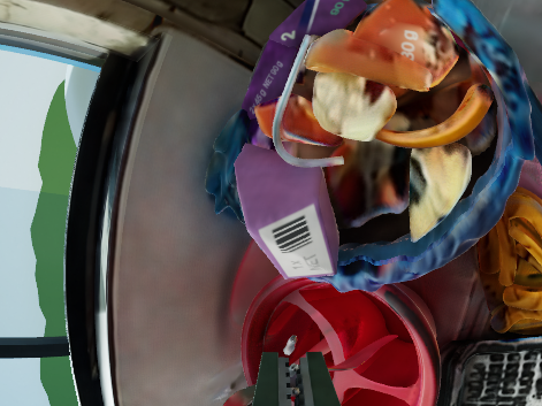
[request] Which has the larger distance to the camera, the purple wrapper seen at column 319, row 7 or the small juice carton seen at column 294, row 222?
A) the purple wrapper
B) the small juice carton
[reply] A
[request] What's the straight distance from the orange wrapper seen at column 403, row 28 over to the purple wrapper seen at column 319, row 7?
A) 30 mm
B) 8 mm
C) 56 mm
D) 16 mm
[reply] C
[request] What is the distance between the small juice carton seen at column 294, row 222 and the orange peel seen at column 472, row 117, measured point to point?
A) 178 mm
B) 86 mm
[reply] B
